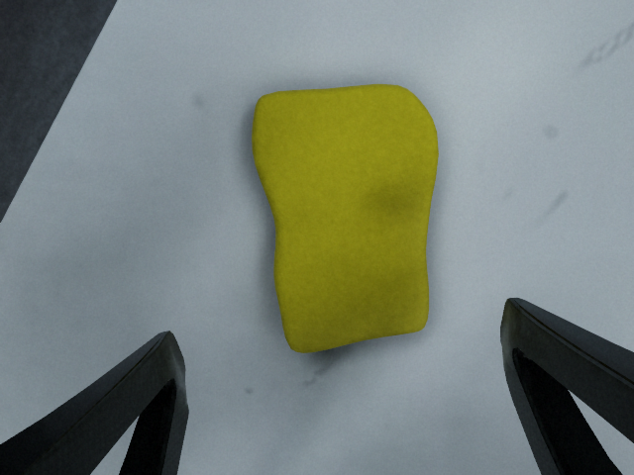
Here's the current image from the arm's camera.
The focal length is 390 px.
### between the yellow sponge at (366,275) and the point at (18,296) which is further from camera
point at (18,296)

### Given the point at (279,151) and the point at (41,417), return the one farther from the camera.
point at (41,417)

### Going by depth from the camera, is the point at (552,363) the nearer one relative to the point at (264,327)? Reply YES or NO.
YES

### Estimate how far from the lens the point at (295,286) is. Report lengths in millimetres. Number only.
143

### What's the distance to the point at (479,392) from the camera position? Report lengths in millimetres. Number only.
180

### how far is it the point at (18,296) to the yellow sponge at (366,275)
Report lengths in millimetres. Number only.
147

